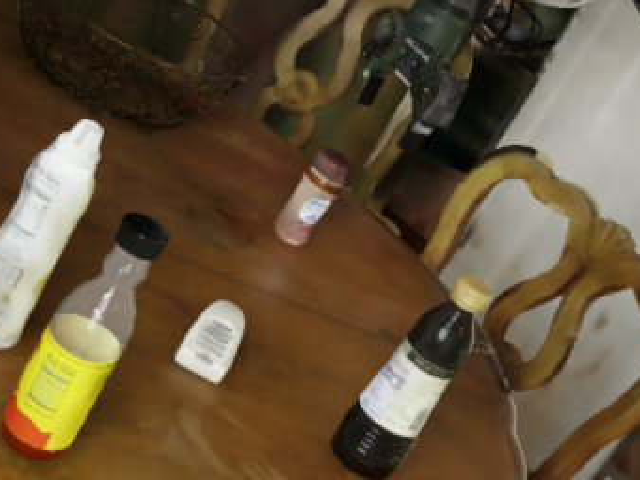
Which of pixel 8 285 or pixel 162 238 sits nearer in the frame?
pixel 162 238

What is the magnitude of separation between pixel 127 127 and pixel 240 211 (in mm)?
177

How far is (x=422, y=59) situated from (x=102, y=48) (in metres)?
0.50

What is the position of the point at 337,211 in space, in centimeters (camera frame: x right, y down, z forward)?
(2.4, -3.7, 172.9)

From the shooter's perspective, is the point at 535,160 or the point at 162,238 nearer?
the point at 162,238

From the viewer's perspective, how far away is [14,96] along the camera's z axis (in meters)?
1.52

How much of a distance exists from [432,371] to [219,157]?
2.009 feet

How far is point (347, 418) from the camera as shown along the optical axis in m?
1.20

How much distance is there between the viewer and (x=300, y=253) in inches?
61.35

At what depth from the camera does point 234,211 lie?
1.56m

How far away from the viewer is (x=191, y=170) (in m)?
1.60

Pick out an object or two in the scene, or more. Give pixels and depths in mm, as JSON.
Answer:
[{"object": "oil bottle", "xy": [89, 356], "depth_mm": 953}, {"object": "spray bottle", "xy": [16, 279], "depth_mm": 1059}, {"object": "wooden chair", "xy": [610, 264], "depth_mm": 1677}, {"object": "dark wire basket", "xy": [238, 80], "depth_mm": 1607}, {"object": "small jar", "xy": [288, 224], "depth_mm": 1551}, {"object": "dark sauce bottle", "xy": [415, 369], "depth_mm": 1159}]

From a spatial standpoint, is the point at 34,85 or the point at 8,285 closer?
the point at 8,285

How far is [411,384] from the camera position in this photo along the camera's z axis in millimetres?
1163

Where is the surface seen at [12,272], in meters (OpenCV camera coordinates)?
(-0.243, 0.026, 1.057)

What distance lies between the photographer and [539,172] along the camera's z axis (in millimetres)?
1792

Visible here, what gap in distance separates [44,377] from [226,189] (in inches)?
26.34

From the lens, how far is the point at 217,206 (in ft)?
5.09
